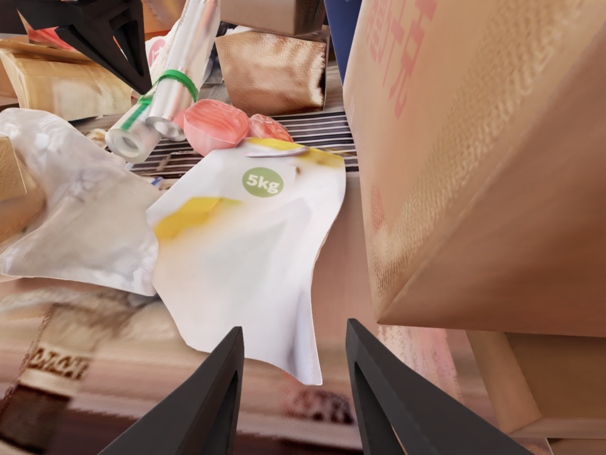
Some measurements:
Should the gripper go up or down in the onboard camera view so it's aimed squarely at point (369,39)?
up

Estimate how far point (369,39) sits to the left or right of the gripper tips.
right by 5.6 cm

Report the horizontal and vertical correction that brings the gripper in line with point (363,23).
right by 5.7 cm; up by 13.0 cm

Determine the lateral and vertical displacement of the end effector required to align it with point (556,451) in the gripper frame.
right by 20.2 cm; down by 16.8 cm

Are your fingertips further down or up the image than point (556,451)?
up

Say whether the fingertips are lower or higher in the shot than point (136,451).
higher

